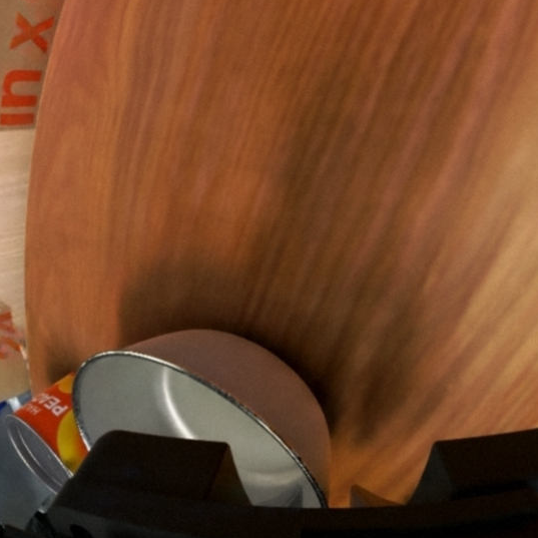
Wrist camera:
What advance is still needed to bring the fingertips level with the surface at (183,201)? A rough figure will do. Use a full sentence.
Depth-wise, along the approach, the surface at (183,201) lies in front of the fingers by 5 centimeters.

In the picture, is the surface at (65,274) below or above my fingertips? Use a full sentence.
In the picture, the surface at (65,274) is above the fingertips.

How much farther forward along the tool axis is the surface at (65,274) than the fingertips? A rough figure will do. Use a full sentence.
The axial distance from the jaws to the surface at (65,274) is 7 centimeters.

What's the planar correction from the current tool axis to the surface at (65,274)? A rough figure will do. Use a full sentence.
The alignment correction needed for the surface at (65,274) in the gripper's frame is 14 centimeters to the left and 6 centimeters up.

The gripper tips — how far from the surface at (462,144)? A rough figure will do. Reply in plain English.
Straight-line range from the fingertips to the surface at (462,144): 14 centimeters.

